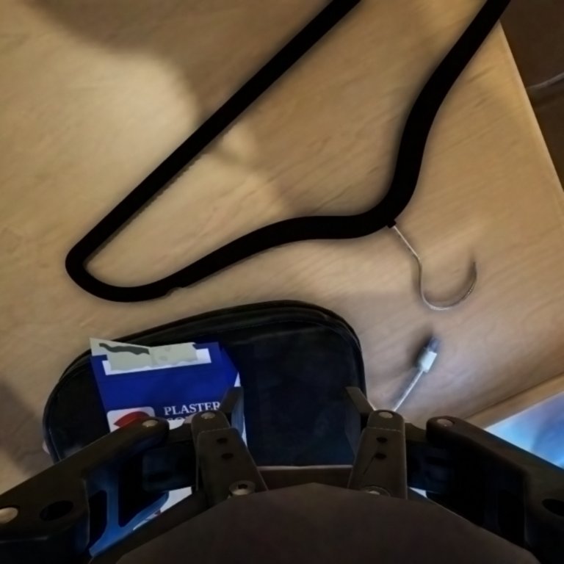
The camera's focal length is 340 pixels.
[request] Report the horizontal and vertical correction that brings the gripper in line with the black clothes hanger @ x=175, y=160.
1. left 8.4 cm, then down 15.1 cm
2. right 8.4 cm, then up 15.1 cm
3. right 8.4 cm, then down 15.1 cm
4. left 8.4 cm, then up 15.1 cm
[reply] 4.
[request] Which way is the white adapter from the gripper, left or right?
1. right
2. left
[reply] 1.
[request] how far sideways is point x=319, y=45 from the tool tip
1. left 2.1 cm
2. right 2.1 cm
[reply] 2.
[request] Looking through the wrist camera, do I go up or down to face point x=159, y=286 head-on?
1. up
2. down
[reply] 1.
